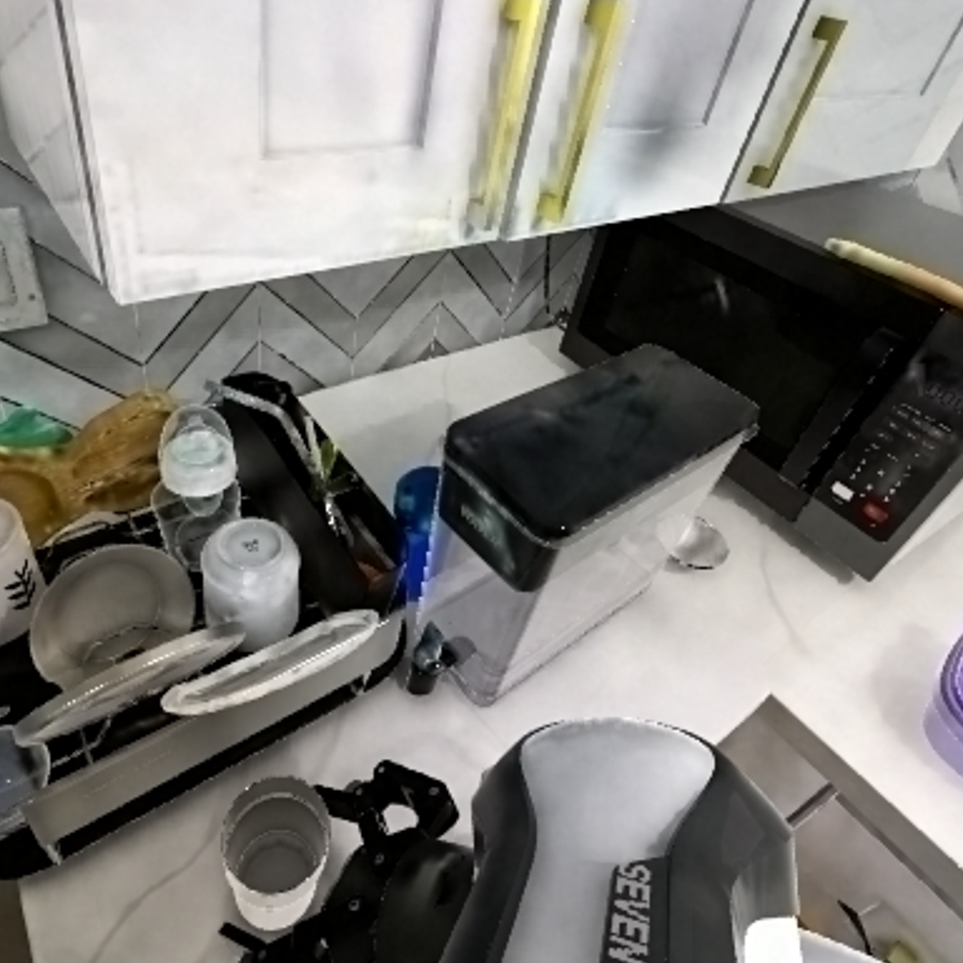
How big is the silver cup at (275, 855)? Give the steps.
Physical span ≈ 10.1 cm
Opposite edges: (275, 775), (275, 930)
Span in pixels = 930 - 775 = 155 px
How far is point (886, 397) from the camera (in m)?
0.690
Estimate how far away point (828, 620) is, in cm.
73.6
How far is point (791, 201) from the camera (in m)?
0.865
